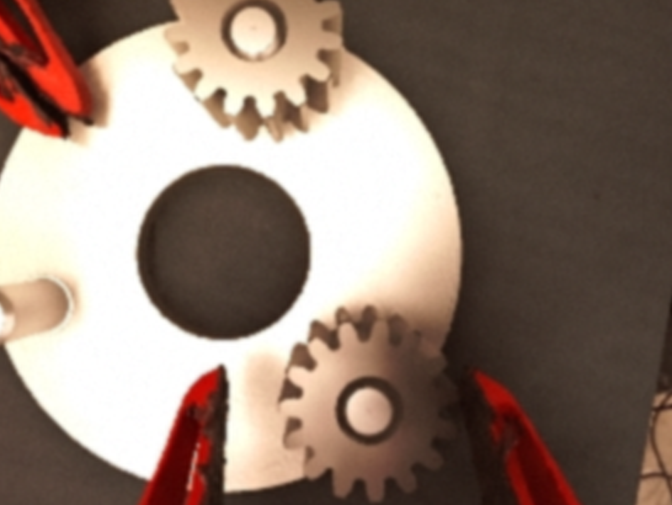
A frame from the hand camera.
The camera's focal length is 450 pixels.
**Question:** gap between jaw tips and pixel column 535, row 378?
**Answer:** 6.3cm

